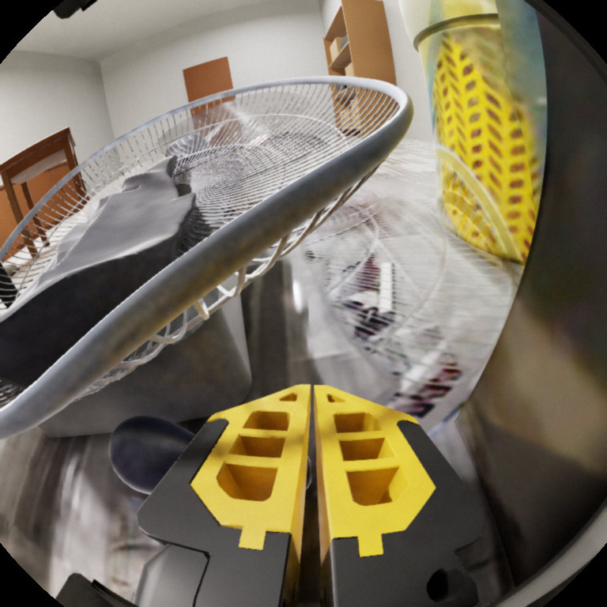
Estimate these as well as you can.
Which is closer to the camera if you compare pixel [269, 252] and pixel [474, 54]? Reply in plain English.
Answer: Pixel [474, 54] is closer.
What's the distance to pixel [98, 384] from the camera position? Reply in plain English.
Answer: Approximately 5.2 cm.
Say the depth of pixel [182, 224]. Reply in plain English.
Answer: It's roughly 13.8 cm from the lens.
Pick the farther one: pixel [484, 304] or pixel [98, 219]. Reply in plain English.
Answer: Pixel [484, 304] sits farther back.
